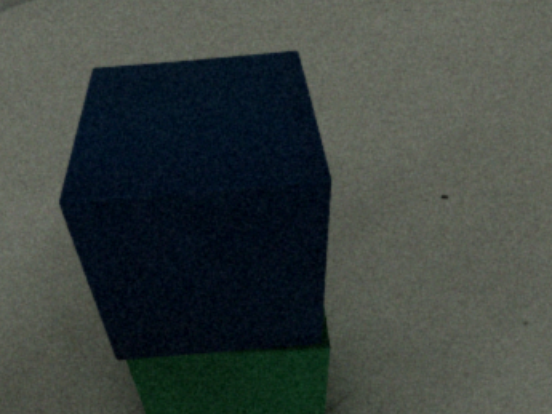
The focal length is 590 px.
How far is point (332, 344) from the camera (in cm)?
20.1
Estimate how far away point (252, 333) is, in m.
0.136
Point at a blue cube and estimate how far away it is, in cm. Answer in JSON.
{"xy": [228, 168], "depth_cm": 11.0}
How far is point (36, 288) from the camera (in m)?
0.227
